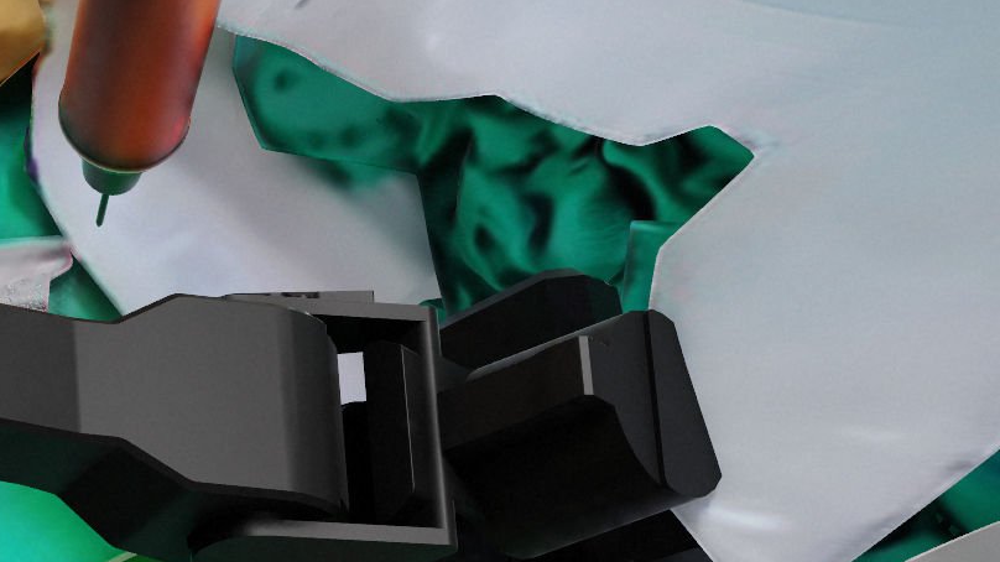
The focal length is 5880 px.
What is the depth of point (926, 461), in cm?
169.7
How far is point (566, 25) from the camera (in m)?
1.721
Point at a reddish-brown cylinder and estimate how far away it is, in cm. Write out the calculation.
Location: (108, 105)
Endpoints: (68, 58), (196, 90)
Size in the image = √((196 − 68)² + (90 − 58)²) = 132 px
Actual size ≈ 4.0 cm
Distance from the camera = focal length × actual size ÷ size in the image = 5880 × 4.0 ÷ 132 = 178.2 cm
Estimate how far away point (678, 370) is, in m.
1.686
